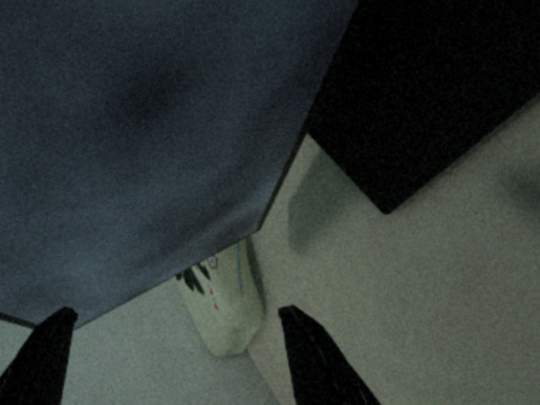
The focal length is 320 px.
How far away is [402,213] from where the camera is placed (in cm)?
29.0

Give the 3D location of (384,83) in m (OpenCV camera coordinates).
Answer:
(0.059, -0.070, 0.238)

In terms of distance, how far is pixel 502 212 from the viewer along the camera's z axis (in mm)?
234

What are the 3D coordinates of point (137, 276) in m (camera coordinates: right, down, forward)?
(-0.121, 0.066, 0.258)

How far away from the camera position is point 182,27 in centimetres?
10.9

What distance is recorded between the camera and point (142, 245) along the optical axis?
21.6cm

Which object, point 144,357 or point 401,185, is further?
point 144,357

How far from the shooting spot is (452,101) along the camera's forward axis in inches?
8.41

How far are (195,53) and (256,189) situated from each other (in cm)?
15.4

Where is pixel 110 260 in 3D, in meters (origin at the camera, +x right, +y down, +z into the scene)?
(-0.116, 0.042, 0.202)

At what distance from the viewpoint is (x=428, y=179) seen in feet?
0.807

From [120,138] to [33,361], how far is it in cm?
9.0

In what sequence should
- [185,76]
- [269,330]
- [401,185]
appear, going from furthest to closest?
[269,330], [401,185], [185,76]

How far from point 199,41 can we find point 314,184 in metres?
0.251

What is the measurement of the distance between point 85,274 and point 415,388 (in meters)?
0.355

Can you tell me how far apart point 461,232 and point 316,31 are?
16.9 centimetres

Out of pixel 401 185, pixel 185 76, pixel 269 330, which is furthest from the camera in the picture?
pixel 269 330

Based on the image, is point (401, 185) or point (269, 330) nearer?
point (401, 185)

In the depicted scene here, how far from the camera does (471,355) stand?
30.0 centimetres

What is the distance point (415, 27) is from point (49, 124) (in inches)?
7.57

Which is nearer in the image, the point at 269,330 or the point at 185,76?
the point at 185,76

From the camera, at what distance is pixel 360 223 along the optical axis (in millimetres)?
332

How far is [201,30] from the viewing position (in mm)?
116
